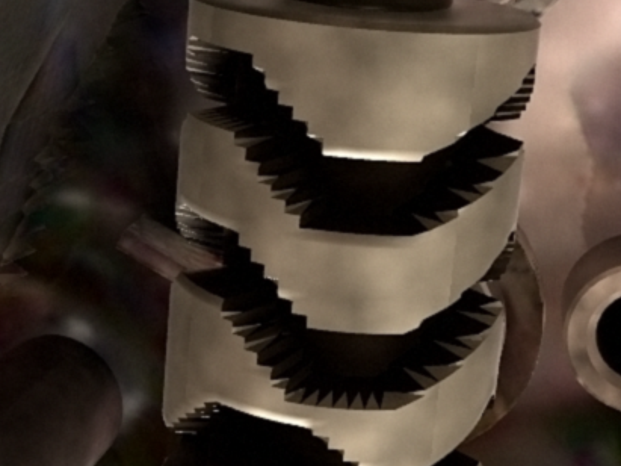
The grooved shift drum at <386, 330> is how far from the camera? I need it in centimetres. Answer: 12.9
Pixel <553, 124> is how far from the camera? I need it in centimetres. Answer: 16.7
Pixel <337, 86> is how far from the camera? I need it in centimetres. Answer: 12.2
Pixel <349, 298> is how far from the camera? I need it in centimetres. Answer: 12.8
Pixel <447, 286> is how far from the camera? I need it in centimetres. Answer: 13.0
Pixel <151, 220> is how far from the camera? I need it in centimetres. Answer: 18.1
How far away does pixel <364, 371> sit from the point where this was shot? I need it in centimetres. Answer: 13.6
